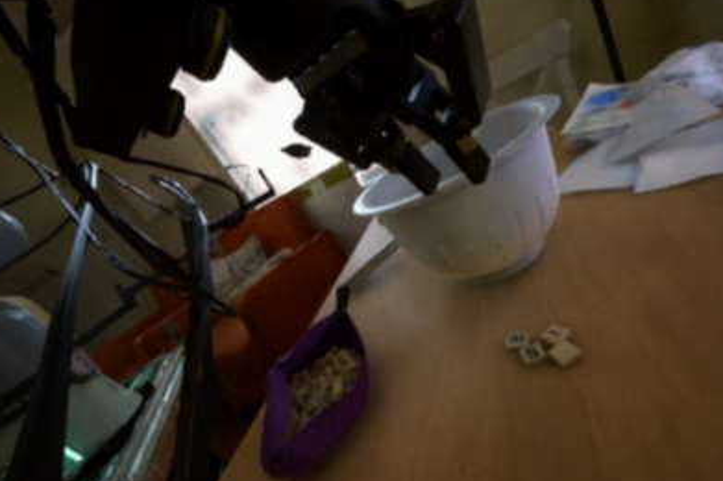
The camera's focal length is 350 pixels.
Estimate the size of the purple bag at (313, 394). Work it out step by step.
True size ≈ 17.7 cm
Edge pixels: (260, 460), (360, 338)
Size in the image = sqrt((360 - 260)^2 + (460 - 338)^2) = 158 px
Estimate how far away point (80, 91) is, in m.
0.113
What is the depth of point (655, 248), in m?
0.340
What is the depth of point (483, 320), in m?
0.383
